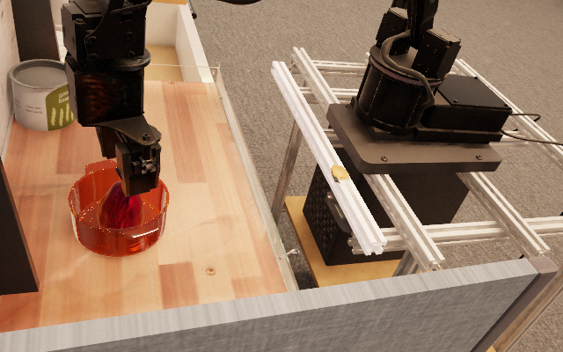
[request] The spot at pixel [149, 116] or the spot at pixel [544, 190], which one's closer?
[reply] The spot at pixel [149, 116]
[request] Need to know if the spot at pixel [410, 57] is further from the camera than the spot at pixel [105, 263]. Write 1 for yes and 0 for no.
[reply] 1
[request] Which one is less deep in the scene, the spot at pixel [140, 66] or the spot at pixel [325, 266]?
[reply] The spot at pixel [140, 66]
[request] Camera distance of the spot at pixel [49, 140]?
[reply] Around 0.514 m
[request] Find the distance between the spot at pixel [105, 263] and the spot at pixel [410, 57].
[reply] Around 0.428 m
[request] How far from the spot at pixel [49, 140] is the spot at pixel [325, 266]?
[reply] Around 0.578 m
